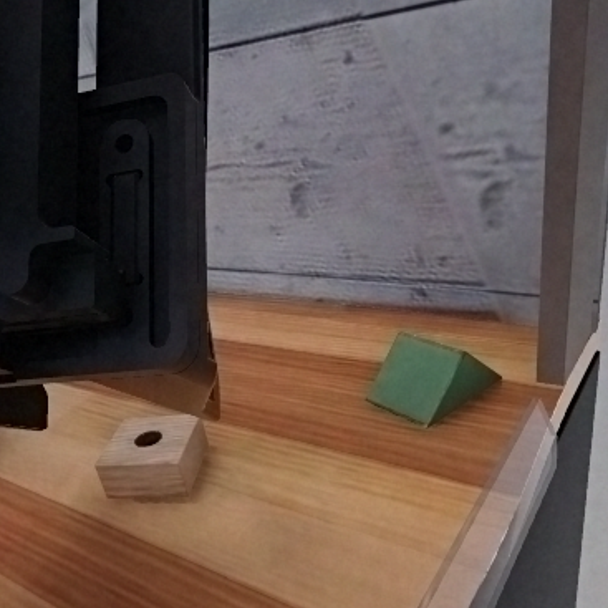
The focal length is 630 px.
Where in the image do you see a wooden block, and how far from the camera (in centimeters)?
(144, 451), 19.6 centimeters

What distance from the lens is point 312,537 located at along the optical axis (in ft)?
0.558

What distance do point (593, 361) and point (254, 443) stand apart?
13.9cm

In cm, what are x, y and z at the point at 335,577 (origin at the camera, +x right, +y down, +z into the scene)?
(0.8, 7.1, 15.6)

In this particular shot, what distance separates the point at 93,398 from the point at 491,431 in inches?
6.44

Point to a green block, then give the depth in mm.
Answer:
(411,375), 223 mm

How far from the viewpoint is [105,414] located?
250mm

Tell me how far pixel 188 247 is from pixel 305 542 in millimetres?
103

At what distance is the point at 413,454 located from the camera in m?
0.199

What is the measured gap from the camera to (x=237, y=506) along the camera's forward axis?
186 millimetres

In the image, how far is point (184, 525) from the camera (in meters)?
0.181

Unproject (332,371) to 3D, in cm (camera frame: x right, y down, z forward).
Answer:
(1.1, 2.8, 25.6)

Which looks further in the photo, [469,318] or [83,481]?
[469,318]

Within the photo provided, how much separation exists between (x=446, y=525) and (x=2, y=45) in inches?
5.83

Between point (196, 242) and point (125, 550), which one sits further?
point (125, 550)

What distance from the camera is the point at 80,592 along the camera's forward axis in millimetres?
161

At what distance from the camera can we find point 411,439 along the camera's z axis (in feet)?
0.676

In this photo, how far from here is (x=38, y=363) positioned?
0.100 metres
